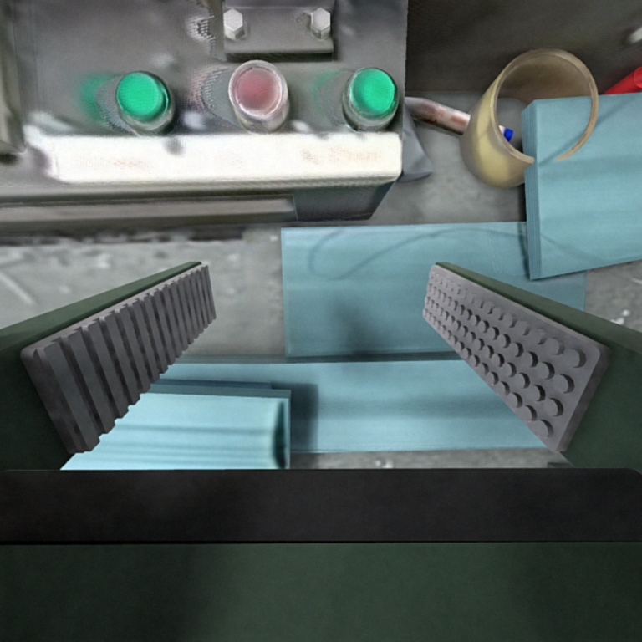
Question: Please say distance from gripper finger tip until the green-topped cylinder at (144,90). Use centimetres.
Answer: ~13.7 centimetres

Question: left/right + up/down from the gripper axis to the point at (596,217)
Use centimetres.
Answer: right 21.8 centimetres / up 2.4 centimetres

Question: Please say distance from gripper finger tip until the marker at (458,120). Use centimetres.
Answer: ~21.9 centimetres

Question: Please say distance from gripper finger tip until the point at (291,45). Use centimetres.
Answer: ~13.4 centimetres

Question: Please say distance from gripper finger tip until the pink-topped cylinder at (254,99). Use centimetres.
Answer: ~10.7 centimetres

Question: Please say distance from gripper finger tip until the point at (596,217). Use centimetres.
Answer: ~24.5 centimetres

